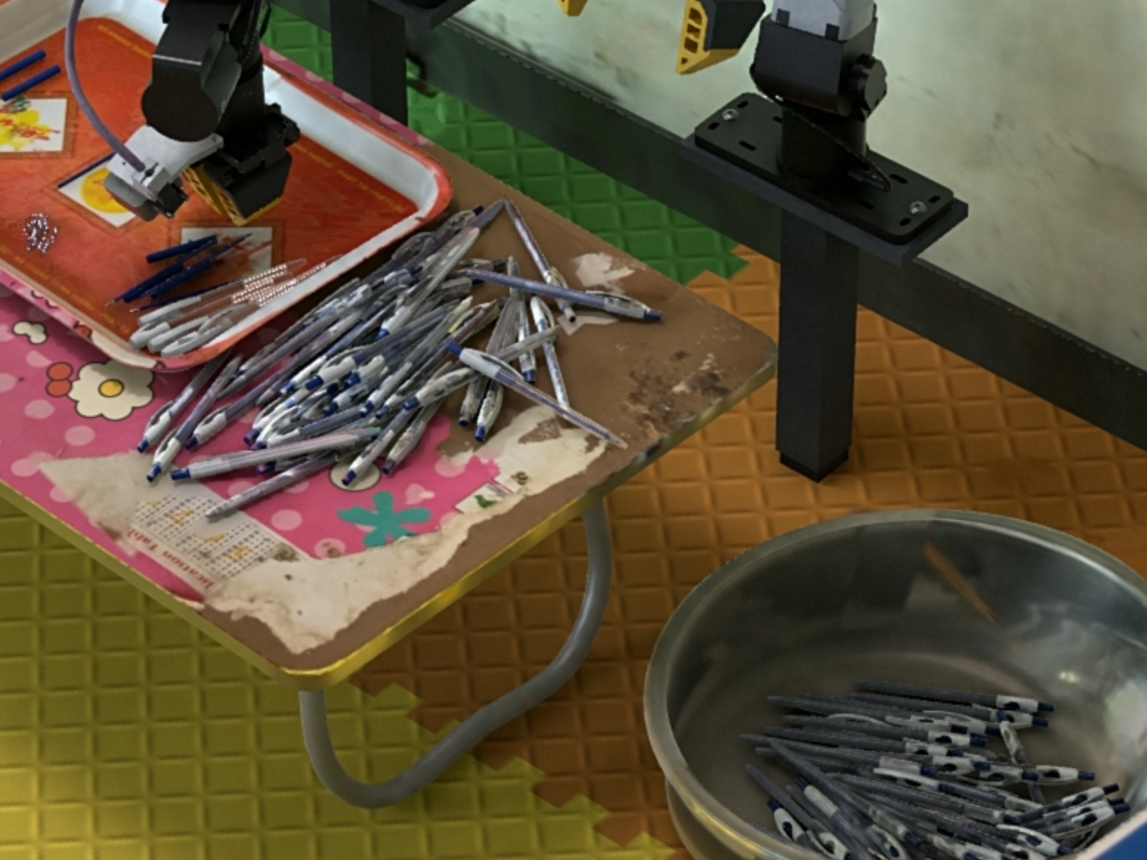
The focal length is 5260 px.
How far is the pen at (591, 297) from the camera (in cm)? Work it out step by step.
Actual size ≈ 14.3 cm
Endpoints: (469, 268), (661, 314)
Size in the image = √((661 − 469)² + (314 − 268)²) = 197 px
Depth = focal length × actual size / size in the image = 5260 × 14.3 / 197 = 381.8 cm
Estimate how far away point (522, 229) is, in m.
3.86
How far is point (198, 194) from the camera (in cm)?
390.8
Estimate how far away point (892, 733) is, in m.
3.80
